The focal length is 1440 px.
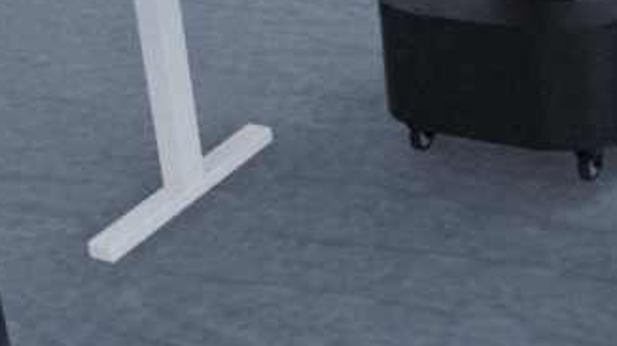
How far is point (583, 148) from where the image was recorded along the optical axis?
3111mm

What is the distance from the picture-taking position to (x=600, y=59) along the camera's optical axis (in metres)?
3.02

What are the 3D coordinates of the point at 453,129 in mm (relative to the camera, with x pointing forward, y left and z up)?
(3226, -318, 97)

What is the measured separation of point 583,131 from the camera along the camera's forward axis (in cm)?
309.3

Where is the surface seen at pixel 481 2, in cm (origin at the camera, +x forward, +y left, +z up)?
(316.0, -37.3, 36.9)

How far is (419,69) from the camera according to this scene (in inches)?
126.09

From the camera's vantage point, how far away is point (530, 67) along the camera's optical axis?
3.05 metres

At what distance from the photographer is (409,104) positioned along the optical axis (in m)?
3.27

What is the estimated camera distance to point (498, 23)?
304.6 centimetres

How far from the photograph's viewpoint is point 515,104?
3.11 meters

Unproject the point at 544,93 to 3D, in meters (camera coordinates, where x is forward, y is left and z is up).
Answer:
(3.066, -0.489, 0.167)

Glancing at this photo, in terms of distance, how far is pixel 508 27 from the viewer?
303.3 cm
